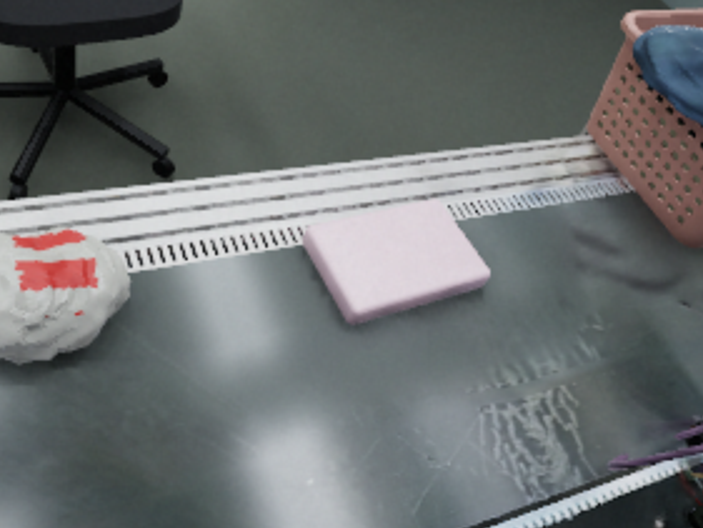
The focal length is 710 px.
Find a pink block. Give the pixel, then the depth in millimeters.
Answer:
[414,248], 824 millimeters

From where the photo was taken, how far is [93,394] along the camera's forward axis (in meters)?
0.637

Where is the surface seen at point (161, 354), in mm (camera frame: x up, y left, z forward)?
(-87, 185, 681)

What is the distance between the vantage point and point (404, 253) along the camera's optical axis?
0.815 meters

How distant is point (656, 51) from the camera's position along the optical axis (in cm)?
92.1

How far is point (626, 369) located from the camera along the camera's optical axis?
846 mm

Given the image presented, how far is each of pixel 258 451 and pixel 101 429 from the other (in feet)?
0.465

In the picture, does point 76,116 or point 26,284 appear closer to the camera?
point 26,284

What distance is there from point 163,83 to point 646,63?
1476 millimetres

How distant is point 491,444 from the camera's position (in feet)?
2.400

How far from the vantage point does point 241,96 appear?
212.2 cm

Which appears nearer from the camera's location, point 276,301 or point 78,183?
point 276,301

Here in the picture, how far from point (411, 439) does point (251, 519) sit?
0.583 ft

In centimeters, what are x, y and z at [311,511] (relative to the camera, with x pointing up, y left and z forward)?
(-21.7, 3.7, 63.4)

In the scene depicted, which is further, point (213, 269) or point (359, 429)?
point (213, 269)

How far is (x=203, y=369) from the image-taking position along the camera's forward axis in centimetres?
68.5

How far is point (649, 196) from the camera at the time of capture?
1.043 metres

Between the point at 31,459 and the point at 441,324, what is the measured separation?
0.439m
